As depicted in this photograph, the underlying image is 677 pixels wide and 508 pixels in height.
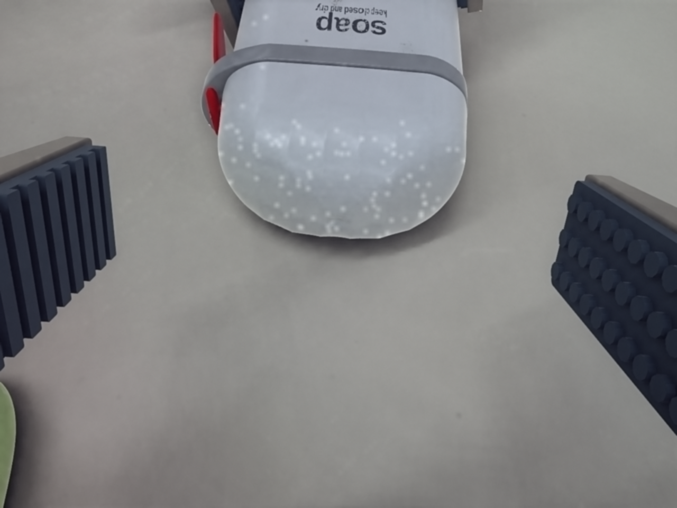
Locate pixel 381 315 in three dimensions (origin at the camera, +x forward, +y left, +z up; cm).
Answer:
(15.1, -1.2, -1.7)

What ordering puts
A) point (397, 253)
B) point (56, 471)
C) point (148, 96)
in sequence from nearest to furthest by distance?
point (56, 471), point (397, 253), point (148, 96)

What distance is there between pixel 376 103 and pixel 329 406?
3.05 inches

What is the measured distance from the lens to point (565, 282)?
8.7 centimetres

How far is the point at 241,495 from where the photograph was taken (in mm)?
130

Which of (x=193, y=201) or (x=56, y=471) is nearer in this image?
(x=56, y=471)

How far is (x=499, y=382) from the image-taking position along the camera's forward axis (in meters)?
0.145

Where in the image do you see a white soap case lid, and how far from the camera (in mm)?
(323, 136), 125 mm

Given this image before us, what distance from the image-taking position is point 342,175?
4.97 inches

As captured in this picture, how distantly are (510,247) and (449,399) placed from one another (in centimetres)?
5.1

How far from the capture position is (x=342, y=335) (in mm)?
148

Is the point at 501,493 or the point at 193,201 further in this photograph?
the point at 193,201

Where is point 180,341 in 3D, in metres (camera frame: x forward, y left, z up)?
(0.145, 0.043, -0.024)

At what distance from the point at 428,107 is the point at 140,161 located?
0.094 metres

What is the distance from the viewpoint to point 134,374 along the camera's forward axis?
0.462 feet

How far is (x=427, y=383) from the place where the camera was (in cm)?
14.4

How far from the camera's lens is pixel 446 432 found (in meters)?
0.139

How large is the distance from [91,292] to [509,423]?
0.119 m
